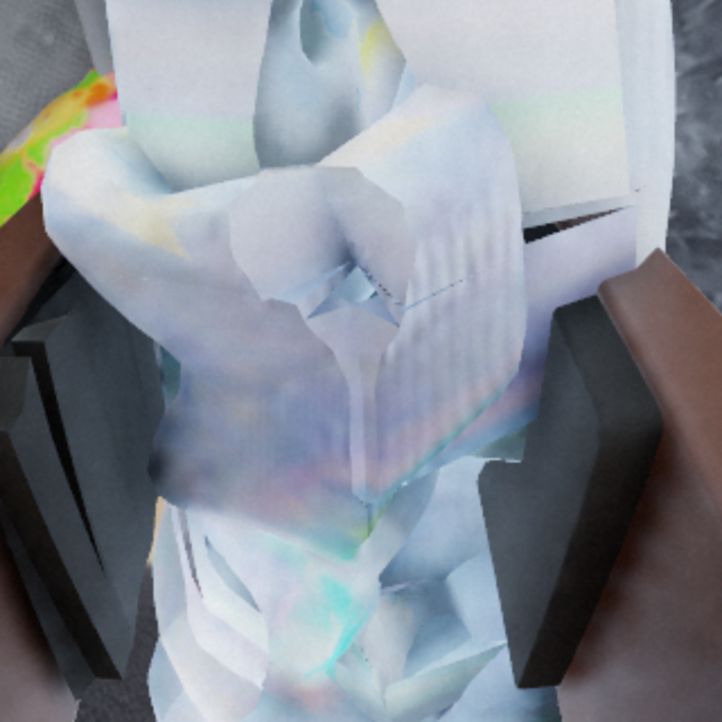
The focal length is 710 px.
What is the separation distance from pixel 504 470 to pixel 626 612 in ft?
0.058

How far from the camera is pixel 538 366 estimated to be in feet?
0.129

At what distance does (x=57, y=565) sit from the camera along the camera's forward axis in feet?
0.119

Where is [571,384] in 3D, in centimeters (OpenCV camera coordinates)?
(1.1, 0.1, 3.5)

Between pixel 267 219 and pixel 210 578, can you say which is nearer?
pixel 267 219

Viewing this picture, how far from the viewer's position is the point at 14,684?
34mm

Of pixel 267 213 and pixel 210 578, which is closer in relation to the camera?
pixel 267 213

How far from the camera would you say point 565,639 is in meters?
0.041

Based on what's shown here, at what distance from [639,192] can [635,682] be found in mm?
26

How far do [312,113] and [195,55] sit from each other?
1.3 centimetres

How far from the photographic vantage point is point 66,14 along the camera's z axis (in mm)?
248

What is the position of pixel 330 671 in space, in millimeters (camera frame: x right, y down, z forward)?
(-2, 27, 58)

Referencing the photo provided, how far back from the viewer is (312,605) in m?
0.051

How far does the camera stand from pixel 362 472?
0.122 feet

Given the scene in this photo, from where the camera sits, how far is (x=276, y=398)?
38 mm
